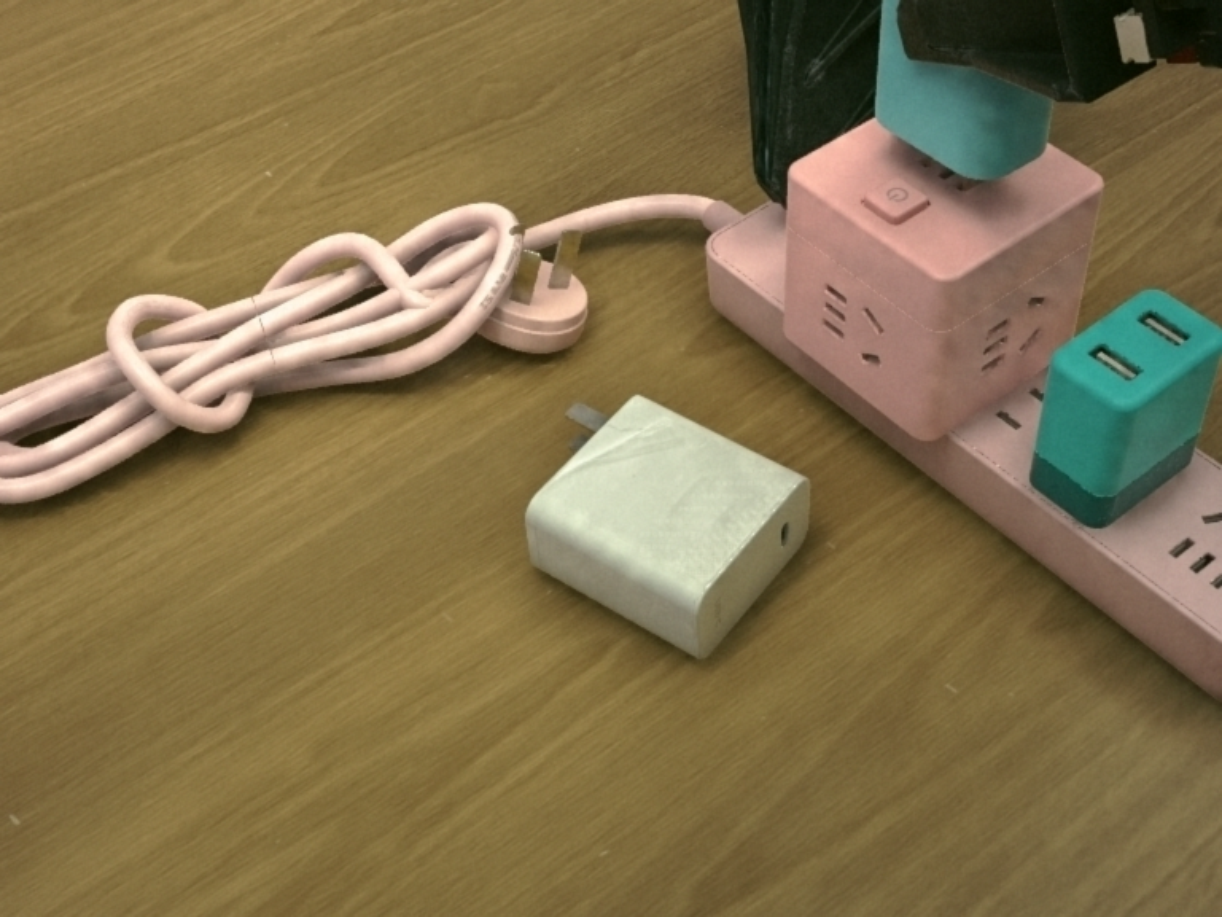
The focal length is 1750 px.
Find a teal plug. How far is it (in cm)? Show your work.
Position in the image: (1114, 425)
Edges: (1087, 526), (1155, 290)
Size in the image = sqrt((1155 - 1087)**2 + (526 - 290)**2) = 246 px
Actual size ~ 6.1 cm
Distance = focal length * actual size / size in the image = 1750 * 6.1 / 246 = 43.4 cm
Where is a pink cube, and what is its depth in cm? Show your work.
Position in the image: (896, 282)
Edges: (786, 262), (1080, 306)
Size in the image = sqrt((1080 - 786)**2 + (306 - 262)**2) = 297 px
Actual size ~ 7.9 cm
Distance = focal length * actual size / size in the image = 1750 * 7.9 / 297 = 46.5 cm
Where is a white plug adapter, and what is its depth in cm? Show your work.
Position in the image: (694, 495)
Edges: (558, 471), (772, 578)
Size in the image = sqrt((772 - 558)**2 + (578 - 471)**2) = 239 px
Actual size ~ 6.3 cm
Distance = focal length * actual size / size in the image = 1750 * 6.3 / 239 = 46.1 cm
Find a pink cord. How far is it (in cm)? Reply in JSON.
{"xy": [497, 273], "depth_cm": 51.0}
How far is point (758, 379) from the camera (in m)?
0.518
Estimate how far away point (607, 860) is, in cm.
41.4
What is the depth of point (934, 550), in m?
0.471
